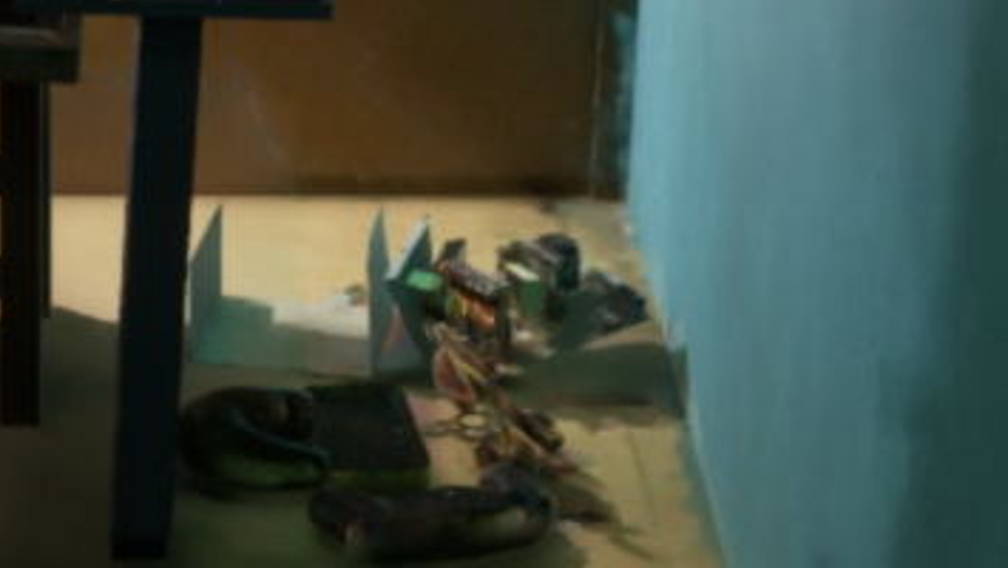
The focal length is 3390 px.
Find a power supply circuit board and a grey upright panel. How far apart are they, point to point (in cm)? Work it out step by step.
Power supply circuit board: pixel (495, 316), depth ~ 265.1 cm
Grey upright panel: pixel (214, 333), depth ~ 276.9 cm
Gap in the image plane ~ 22.7 cm
Depth gap = 276.9 - 265.1 = 11.8 cm
Total distance = sqrt(gap in the image plane**2 + depth gap**2) = sqrt(22.7**2 + 11.8**2) = 25.6 cm
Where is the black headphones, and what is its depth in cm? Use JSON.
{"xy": [254, 447], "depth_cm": 248.3}
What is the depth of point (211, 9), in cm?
224.5
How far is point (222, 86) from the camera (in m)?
3.03
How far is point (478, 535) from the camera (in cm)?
239.7
